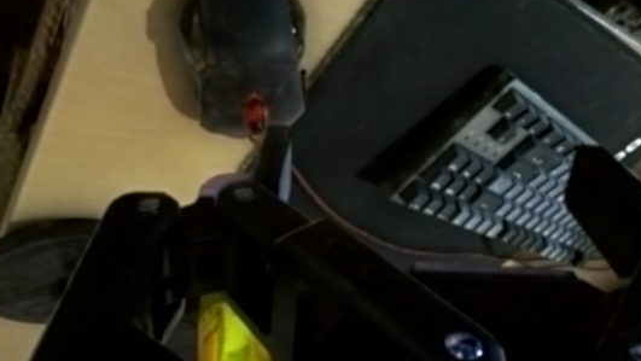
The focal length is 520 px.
### In this wrist-cam shot, is the black computer mouse @ (260, 65) right of the fingers?
no

### Lining up with the spot at pixel (327, 150) — what's the left/right and up/down move for the gripper, in mm?
35 mm left and 99 mm down, then it's aligned.

### Give me the range from the camera to the spot at pixel (221, 86). Answer in mm.
Approximately 276 mm.

### Measure the sideways offset of the spot at pixel (221, 86) from the jaws. Answer in mm.
My estimate is 90 mm left.

### please estimate depth for the black computer mouse @ (260, 65)
Answer in mm.
Roughly 266 mm.

